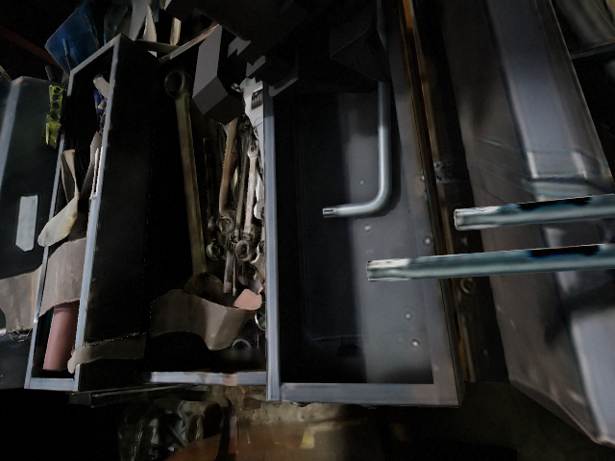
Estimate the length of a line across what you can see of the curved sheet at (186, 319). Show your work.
Physical size: about 9.5 cm
Opposite edges: (149, 319), (248, 319)
Size in the image = 248 - 149 = 99 px
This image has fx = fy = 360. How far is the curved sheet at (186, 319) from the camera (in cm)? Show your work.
Depth = focal length * physical size / size in the image = 360 * 9.5 / 99 = 34.5 cm
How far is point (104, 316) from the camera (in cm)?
30.4
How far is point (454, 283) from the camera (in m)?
0.20
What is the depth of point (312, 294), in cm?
24.8
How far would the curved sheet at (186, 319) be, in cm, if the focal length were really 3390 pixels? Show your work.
Depth = focal length * physical size / size in the image = 3390 * 9.5 / 99 = 325.3 cm
